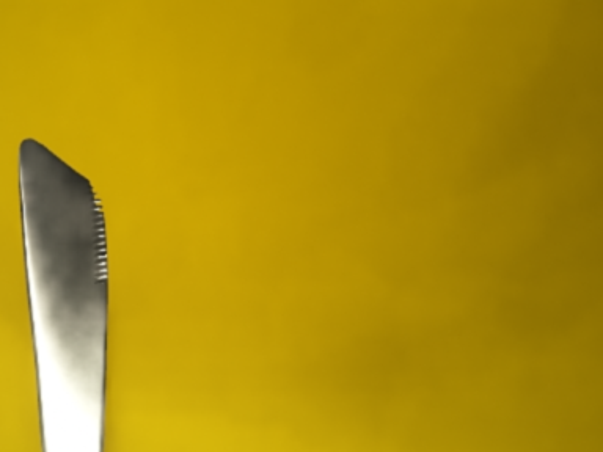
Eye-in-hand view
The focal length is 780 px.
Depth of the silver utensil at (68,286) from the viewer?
~0.138 metres
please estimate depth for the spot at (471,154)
~0.140 metres
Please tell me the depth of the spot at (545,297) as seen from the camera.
~0.147 metres
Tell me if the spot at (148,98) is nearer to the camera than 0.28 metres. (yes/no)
yes
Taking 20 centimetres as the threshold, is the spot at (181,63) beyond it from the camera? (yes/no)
no
